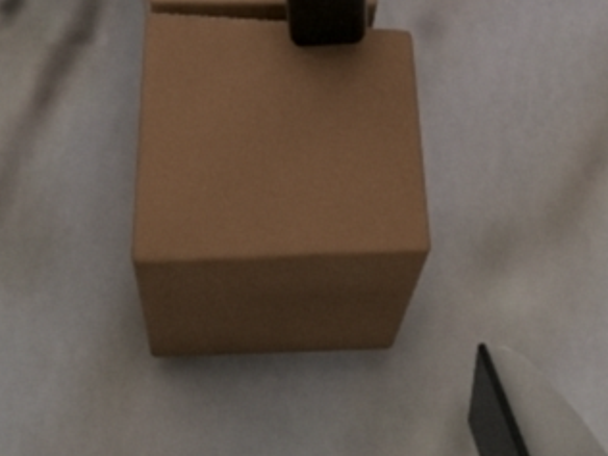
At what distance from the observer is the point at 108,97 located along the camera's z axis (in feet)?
0.883

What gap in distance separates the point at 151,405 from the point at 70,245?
1.78 inches

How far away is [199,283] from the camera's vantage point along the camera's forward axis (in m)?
0.200

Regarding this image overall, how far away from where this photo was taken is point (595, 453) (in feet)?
0.475

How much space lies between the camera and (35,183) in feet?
0.842

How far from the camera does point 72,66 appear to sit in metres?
0.273

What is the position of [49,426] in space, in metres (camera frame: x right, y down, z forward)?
(-0.057, 0.044, 0.229)

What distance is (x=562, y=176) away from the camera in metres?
0.268

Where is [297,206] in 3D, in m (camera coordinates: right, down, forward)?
(-0.001, -0.004, 0.197)

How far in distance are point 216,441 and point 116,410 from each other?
0.024 meters

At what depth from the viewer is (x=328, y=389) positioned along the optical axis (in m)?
0.238

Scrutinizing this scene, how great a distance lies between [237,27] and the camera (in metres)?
0.215

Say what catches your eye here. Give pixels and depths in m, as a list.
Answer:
- light-brown block (303,249): 0.193 m
